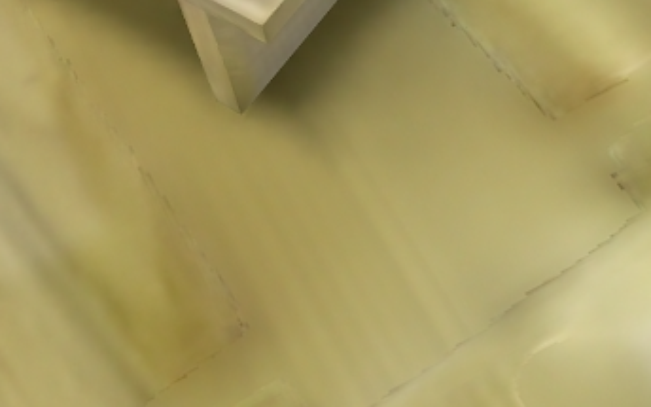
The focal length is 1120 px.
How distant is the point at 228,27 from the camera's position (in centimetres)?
24.5

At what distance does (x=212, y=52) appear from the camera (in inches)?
9.80

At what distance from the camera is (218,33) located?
24.3cm

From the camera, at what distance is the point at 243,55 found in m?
0.256
